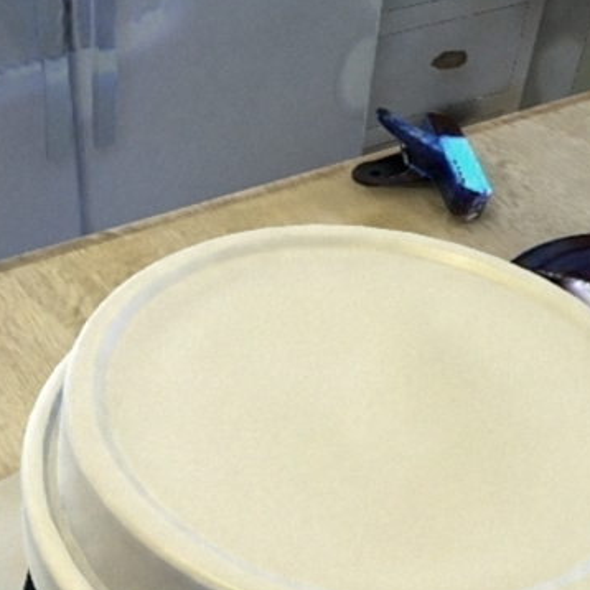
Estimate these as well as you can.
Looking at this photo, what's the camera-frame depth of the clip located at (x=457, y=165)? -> 20.4in
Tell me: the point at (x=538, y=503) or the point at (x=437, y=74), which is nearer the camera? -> the point at (x=538, y=503)
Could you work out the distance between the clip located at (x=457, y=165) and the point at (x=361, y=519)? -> 16.6in
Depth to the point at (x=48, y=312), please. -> 16.8in
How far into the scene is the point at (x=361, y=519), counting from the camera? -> 4.3in
